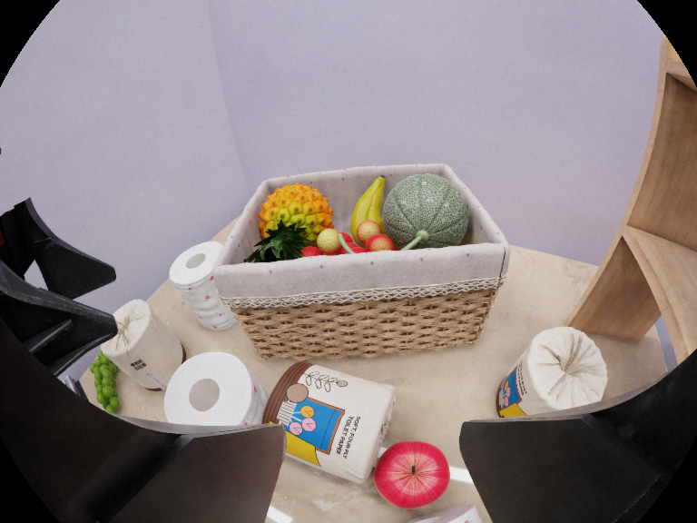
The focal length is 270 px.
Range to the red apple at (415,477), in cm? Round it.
roughly 19 centimetres
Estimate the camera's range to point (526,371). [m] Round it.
roughly 0.22 metres
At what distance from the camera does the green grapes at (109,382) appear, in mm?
roughly 307 millimetres
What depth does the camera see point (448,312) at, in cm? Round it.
roughly 31 centimetres
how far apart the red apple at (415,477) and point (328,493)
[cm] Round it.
roughly 11 centimetres
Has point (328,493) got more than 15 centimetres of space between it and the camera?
yes
